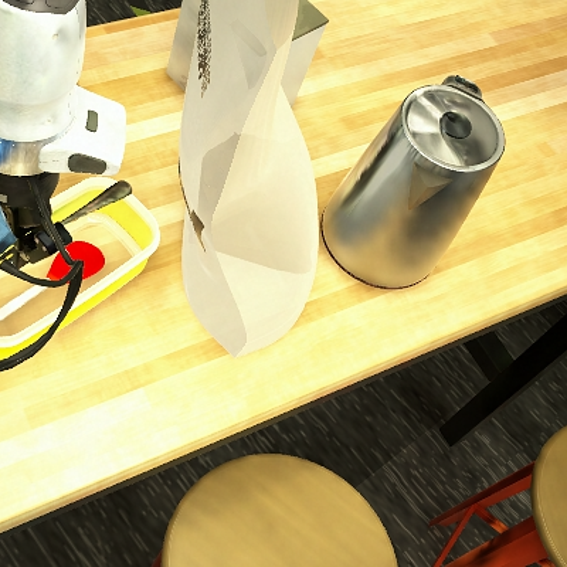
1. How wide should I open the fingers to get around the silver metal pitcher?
5.3 inches
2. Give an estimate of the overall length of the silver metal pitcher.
10.2 inches
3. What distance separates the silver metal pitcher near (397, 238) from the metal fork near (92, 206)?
13.7 inches
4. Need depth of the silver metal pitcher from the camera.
39.9 inches
